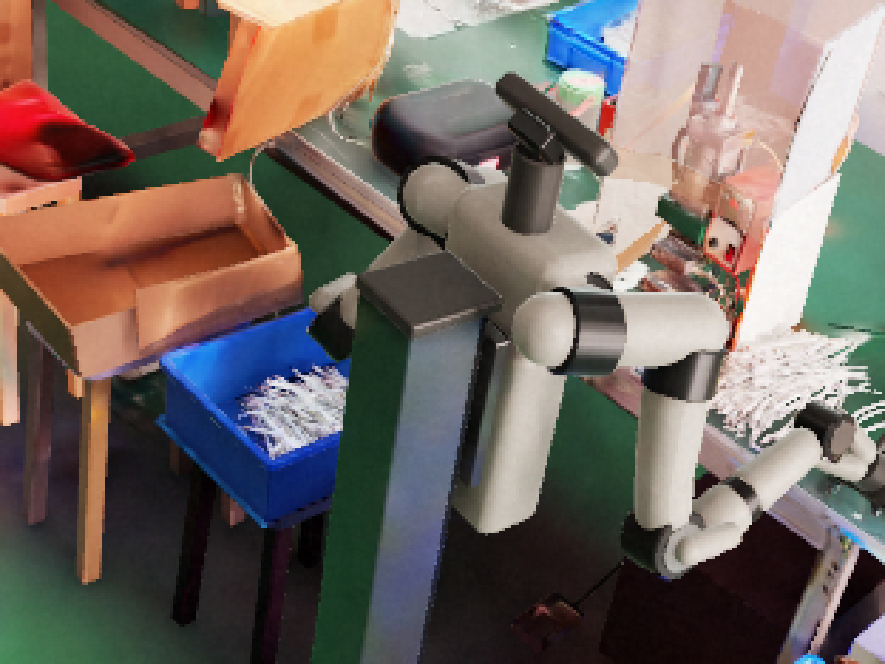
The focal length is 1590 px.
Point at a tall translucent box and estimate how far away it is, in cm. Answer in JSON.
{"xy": [789, 52], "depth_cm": 226.2}
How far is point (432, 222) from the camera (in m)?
1.87
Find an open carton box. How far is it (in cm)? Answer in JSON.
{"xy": [52, 282], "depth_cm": 265.6}
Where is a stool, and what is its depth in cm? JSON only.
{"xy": [273, 580], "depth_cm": 262.0}
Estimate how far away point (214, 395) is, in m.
2.65
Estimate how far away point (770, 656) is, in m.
2.76
